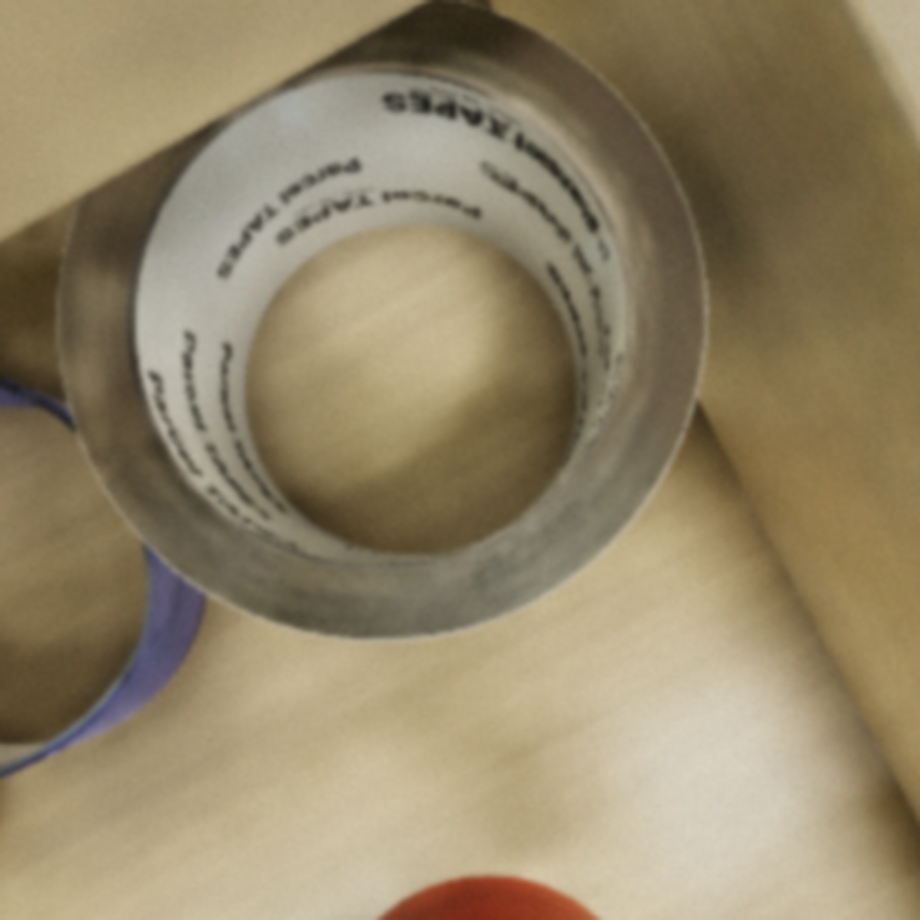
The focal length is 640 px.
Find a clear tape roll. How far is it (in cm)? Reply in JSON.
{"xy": [196, 230], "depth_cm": 11.1}
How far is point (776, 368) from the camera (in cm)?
11.2
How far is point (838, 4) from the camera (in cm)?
6.7
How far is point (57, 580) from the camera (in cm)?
15.1
